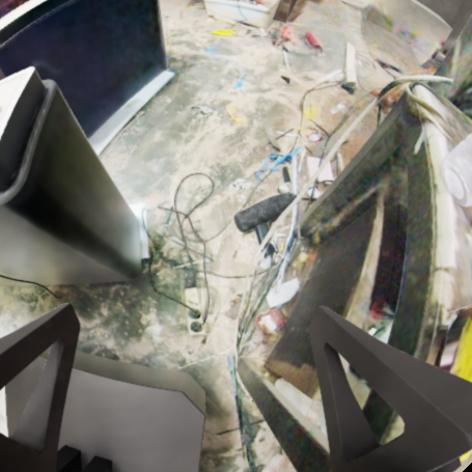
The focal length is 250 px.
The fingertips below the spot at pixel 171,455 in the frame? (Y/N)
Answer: N.
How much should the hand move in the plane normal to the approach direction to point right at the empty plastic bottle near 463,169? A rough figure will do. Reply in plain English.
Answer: To center the empty plastic bottle near 463,169 on the tool axis, the gripper moves 0.24 metres right and 0.06 metres up.
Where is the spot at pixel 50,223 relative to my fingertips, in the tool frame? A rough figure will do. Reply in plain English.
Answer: The fingertips will meet the spot at pixel 50,223 after a gripper-frame move of 0.24 metres left, 0.07 metres down and 0.24 metres forward.
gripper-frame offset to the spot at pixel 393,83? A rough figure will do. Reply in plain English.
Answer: 0.31 metres right, 0.16 metres up and 0.28 metres forward to reach the spot at pixel 393,83.
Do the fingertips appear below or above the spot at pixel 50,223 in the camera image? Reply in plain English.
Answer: In the camera image, the fingertips are below the spot at pixel 50,223.
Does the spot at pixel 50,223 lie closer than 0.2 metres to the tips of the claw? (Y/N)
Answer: N.
